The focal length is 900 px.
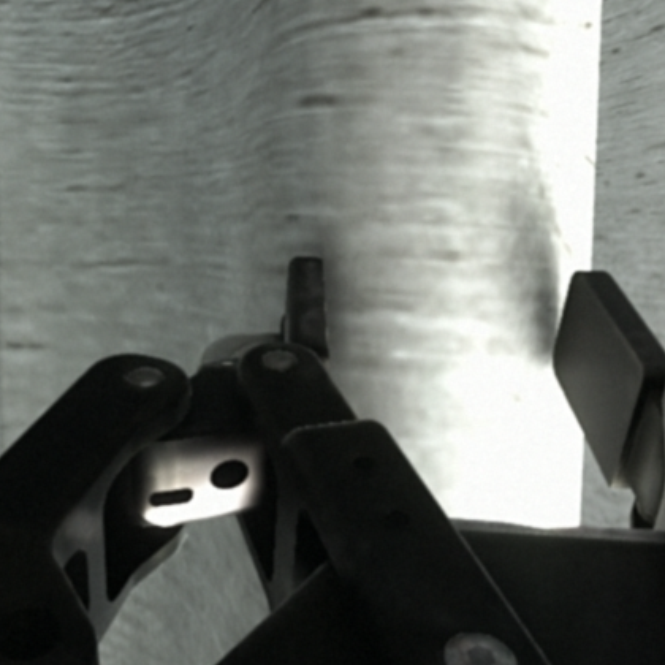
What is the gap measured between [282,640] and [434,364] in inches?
3.19

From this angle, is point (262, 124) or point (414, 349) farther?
point (262, 124)

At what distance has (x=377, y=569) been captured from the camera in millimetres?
84

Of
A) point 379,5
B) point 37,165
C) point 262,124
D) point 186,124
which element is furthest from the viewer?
point 37,165

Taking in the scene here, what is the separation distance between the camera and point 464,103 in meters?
0.153

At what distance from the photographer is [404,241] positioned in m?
0.156

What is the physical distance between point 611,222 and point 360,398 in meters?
0.161

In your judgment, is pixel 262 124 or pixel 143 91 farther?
pixel 143 91

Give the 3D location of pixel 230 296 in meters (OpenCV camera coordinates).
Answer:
(-0.024, -0.008, 0.207)

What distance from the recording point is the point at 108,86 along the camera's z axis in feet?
0.824

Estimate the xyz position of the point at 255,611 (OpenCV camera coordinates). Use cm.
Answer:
(-1.6, 5.6, 18.3)

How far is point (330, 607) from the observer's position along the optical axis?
8.8 cm

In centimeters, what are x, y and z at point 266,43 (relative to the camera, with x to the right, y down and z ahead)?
(-1.3, -5.8, 17.6)

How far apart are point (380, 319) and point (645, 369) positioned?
0.145 feet

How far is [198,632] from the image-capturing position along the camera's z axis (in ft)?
0.771

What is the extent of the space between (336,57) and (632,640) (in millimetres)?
107

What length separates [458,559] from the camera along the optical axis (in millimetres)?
86

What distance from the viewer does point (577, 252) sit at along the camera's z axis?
18.2cm

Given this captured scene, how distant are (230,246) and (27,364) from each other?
0.325 ft

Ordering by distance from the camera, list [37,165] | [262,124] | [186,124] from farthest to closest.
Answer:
[37,165] > [186,124] > [262,124]

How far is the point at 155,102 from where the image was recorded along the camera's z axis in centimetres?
24.1

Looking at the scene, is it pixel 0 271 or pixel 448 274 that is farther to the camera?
pixel 0 271

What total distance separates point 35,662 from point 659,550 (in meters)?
0.065
